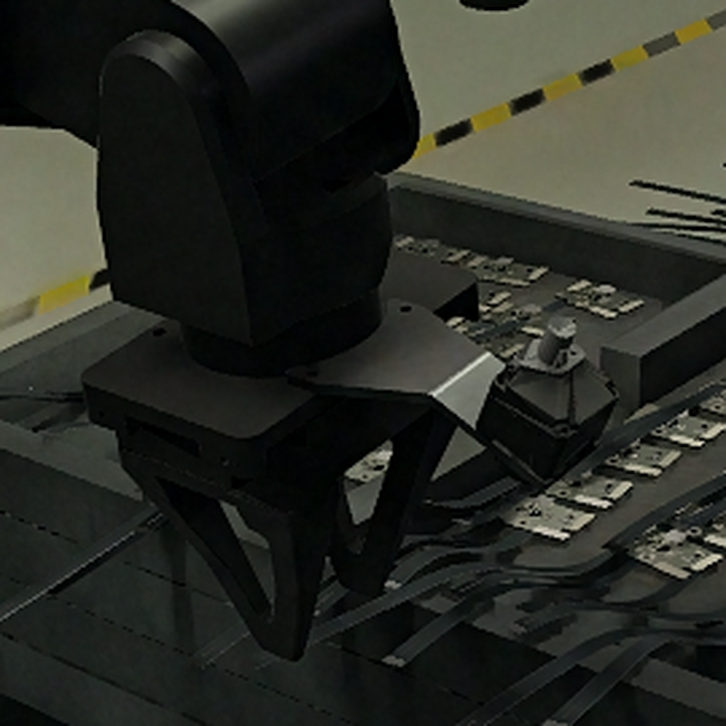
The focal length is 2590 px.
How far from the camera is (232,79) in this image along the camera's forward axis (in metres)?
0.643

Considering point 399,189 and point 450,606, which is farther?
point 399,189

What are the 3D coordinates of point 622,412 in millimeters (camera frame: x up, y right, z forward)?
(-19, 101, 1012)

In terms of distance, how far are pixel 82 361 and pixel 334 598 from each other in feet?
0.884

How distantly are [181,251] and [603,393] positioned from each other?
115mm

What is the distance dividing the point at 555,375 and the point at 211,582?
0.283m

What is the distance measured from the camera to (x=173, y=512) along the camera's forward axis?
733 mm

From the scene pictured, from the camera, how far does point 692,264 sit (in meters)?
1.090

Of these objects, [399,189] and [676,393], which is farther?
[399,189]

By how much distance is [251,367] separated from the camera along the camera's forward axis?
69.5 cm

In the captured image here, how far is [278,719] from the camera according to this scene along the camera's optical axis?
0.914 m

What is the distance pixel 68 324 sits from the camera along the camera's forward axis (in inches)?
42.28

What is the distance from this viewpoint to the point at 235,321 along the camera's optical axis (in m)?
0.671

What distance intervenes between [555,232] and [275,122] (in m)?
0.499

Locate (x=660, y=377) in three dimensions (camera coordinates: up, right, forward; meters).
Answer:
(-0.006, 0.116, 1.016)

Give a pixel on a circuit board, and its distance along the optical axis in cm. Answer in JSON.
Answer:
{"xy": [643, 522], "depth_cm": 91.4}

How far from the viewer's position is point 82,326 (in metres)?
1.070
